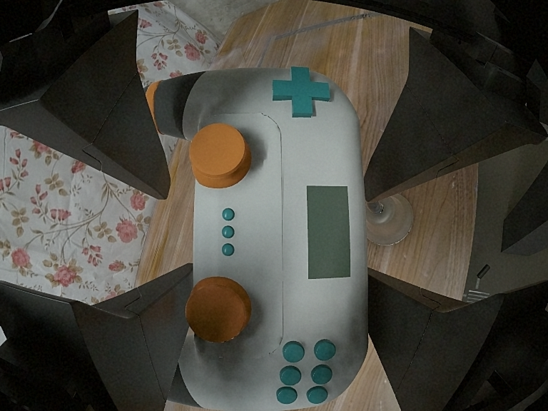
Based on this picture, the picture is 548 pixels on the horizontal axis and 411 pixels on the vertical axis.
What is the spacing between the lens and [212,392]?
0.079m

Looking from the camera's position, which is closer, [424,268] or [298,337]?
[298,337]

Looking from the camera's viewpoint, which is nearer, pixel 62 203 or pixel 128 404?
pixel 128 404

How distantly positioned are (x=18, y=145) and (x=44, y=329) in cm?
69.0

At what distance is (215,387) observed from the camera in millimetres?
79

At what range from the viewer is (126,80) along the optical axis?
69 millimetres

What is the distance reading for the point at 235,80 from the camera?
0.315 feet

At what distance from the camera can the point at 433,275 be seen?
0.944 feet

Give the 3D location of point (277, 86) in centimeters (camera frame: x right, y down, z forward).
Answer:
(0.1, -4.1, 8.6)

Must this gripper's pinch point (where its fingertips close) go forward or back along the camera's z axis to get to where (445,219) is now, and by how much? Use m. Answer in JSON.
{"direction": "forward", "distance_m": 0.188}

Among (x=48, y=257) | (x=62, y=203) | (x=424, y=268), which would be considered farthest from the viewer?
(x=62, y=203)

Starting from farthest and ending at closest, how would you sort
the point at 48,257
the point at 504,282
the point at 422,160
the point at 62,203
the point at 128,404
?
the point at 504,282 → the point at 62,203 → the point at 48,257 → the point at 422,160 → the point at 128,404

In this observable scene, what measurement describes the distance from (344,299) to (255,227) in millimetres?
37

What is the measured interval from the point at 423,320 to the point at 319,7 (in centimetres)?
76.0

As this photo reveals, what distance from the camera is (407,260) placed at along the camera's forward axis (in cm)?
31.4

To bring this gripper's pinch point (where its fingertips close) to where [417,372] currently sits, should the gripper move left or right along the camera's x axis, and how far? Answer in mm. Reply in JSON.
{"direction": "right", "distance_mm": 44}

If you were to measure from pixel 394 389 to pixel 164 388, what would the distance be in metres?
0.076

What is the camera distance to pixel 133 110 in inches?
2.95

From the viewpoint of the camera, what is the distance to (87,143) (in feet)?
0.178

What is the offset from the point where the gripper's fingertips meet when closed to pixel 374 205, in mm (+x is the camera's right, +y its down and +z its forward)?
(111, -30, 171)

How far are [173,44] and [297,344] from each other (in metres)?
0.883

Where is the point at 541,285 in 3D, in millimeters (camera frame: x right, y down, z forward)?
(66, 20, 40)

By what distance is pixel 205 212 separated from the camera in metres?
0.084

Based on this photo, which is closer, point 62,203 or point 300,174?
point 300,174

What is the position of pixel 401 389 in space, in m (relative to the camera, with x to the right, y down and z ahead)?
(0.042, 0.061, 0.067)

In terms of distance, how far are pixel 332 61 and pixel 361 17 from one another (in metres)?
0.148

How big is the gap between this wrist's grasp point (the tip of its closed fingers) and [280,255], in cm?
3.2
